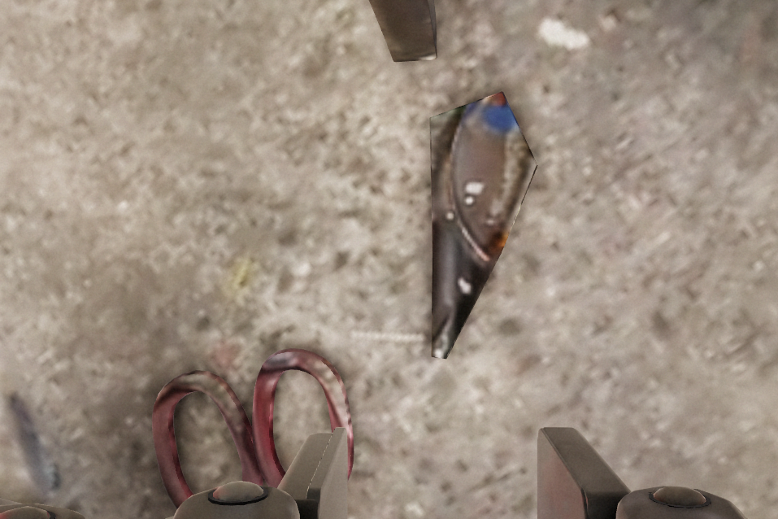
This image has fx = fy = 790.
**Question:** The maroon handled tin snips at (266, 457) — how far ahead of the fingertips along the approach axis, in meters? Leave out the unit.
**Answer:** 0.242

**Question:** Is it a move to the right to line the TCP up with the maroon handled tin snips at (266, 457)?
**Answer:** no

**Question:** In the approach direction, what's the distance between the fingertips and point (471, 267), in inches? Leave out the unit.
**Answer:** 8.8

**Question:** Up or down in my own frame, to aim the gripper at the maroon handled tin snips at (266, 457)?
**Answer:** down

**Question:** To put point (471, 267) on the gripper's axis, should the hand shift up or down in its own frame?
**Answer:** up

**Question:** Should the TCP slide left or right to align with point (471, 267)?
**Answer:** right

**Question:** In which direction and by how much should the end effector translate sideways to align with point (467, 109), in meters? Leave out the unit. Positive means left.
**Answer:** -0.018

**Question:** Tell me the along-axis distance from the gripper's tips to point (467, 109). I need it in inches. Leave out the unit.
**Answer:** 8.4

